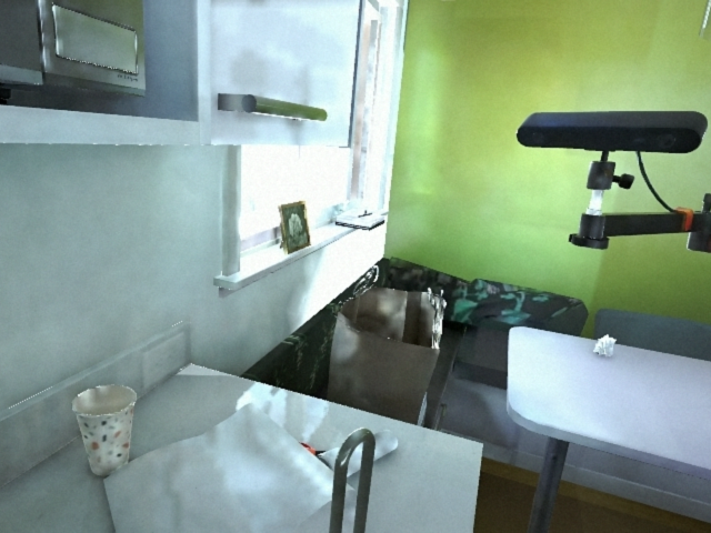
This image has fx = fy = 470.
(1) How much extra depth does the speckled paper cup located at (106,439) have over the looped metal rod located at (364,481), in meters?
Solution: 0.310
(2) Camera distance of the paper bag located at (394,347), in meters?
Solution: 0.973
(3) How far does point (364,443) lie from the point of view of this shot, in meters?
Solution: 0.338
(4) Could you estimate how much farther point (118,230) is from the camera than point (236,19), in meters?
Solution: 0.382
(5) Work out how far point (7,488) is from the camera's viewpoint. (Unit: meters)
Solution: 0.636
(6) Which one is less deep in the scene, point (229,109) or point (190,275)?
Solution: point (229,109)
